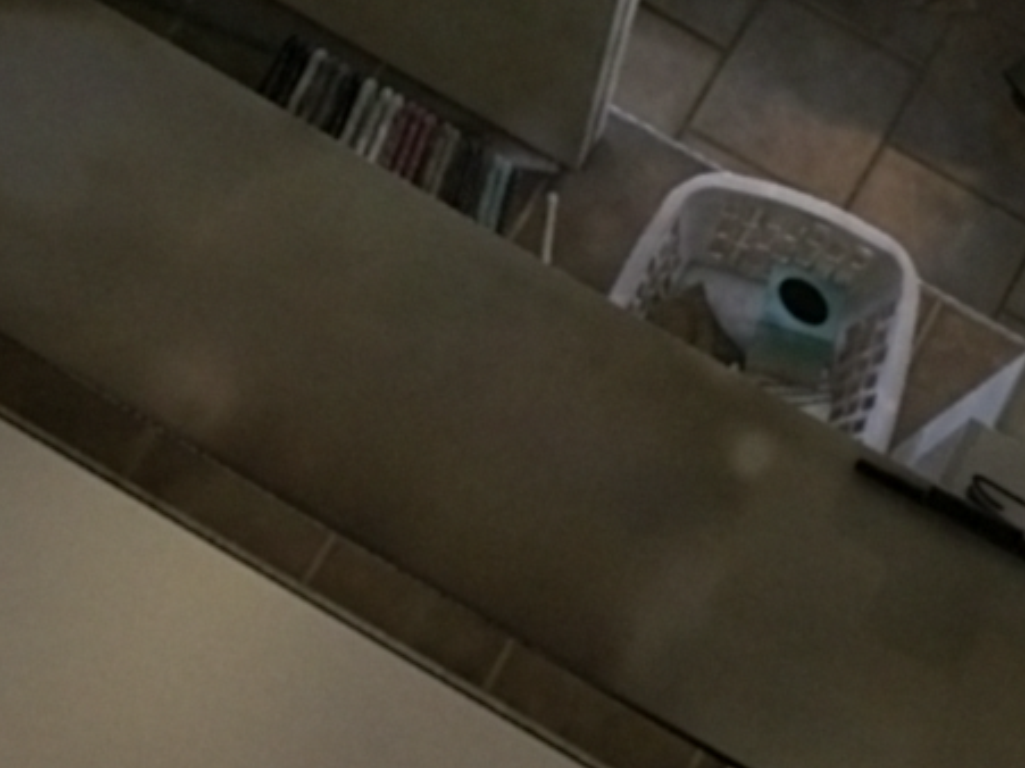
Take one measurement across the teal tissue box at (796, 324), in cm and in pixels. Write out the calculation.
True size ~ 16.9 cm
Endpoints: (780, 381), (812, 273)
Apparent size = sqrt((812 - 780)**2 + (381 - 273)**2) = 113 px
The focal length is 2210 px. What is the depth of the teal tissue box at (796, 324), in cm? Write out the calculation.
Distance = focal length * true size / apparent size = 2210 * 16.9 / 113 = 330.5 cm
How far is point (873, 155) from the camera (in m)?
3.86
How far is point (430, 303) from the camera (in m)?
2.03
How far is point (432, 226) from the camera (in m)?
2.06
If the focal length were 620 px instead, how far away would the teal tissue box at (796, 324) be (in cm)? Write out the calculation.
Distance = focal length * true size / apparent size = 620 * 16.9 / 113 = 92.7 cm
